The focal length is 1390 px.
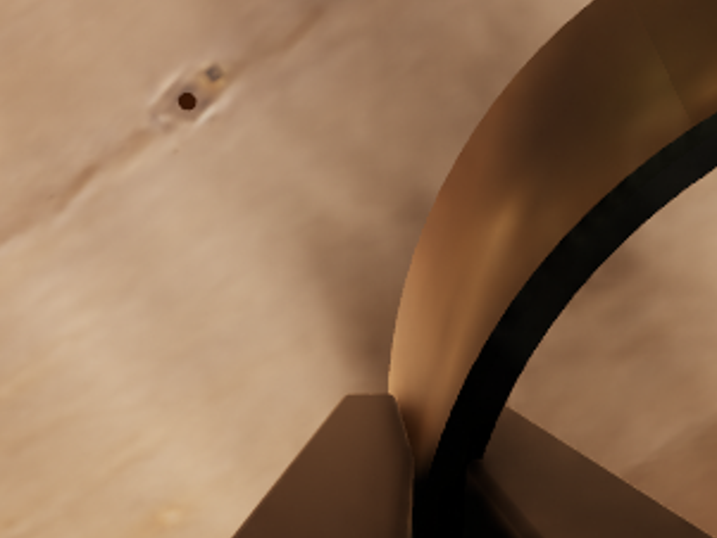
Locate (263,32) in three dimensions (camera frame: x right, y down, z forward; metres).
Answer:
(-0.011, -0.028, 0.161)

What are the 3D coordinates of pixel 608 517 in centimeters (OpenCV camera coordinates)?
(1.5, 1.5, 8.3)

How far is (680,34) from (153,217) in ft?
0.294

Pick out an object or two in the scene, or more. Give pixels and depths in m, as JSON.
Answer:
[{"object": "tape roll", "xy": [615, 105], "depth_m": 0.092}]

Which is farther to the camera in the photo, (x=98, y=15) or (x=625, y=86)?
(x=98, y=15)

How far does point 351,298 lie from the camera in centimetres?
17.6

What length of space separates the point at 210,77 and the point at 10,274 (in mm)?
35

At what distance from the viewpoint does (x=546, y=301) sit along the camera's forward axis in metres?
0.089

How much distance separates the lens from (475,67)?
0.540ft

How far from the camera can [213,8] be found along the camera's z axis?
15.9cm

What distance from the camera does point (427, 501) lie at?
0.094m

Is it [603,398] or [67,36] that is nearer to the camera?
[67,36]

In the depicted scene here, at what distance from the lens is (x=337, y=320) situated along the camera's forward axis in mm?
177

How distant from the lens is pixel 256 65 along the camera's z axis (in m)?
0.162

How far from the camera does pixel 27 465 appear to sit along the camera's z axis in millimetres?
182

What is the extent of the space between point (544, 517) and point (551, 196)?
2.1 centimetres

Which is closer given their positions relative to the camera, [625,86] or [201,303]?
[625,86]
